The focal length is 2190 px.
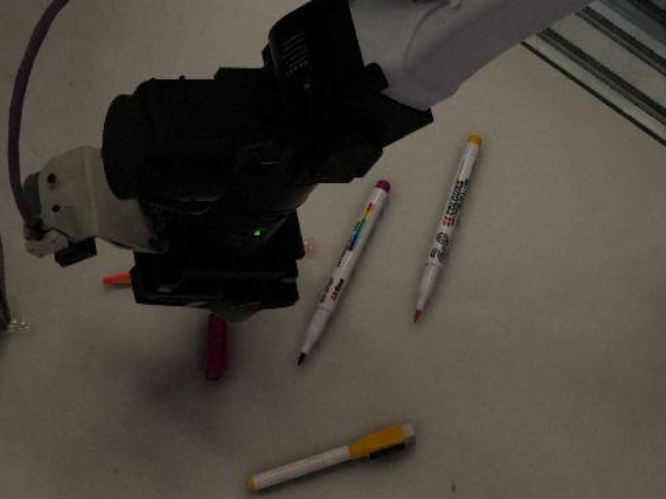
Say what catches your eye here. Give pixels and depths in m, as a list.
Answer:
- purple pen cap [216, 365]: 1.375 m
- white pen [300, 466]: 1.350 m

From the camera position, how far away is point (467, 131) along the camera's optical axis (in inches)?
57.01

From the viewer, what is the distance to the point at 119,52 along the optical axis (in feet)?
4.847

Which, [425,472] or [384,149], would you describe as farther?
[384,149]

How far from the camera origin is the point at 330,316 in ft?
4.590

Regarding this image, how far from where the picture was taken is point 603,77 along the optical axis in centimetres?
147.8

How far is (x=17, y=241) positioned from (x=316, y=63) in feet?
1.225

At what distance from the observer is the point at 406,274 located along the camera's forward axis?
1409 millimetres

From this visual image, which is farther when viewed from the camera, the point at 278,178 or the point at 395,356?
the point at 395,356

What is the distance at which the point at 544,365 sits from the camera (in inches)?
54.43

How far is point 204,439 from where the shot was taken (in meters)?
1.369

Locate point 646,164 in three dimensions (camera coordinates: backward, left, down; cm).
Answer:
(-143.6, -20.5, -5.6)

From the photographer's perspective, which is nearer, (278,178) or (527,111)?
(278,178)

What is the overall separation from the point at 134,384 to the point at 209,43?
24.7 centimetres

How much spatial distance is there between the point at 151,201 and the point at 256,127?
0.068m

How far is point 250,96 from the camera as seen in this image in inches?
45.67

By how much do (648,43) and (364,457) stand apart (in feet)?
1.149

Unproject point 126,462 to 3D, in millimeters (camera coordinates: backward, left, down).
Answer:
(-1364, 128, 133)
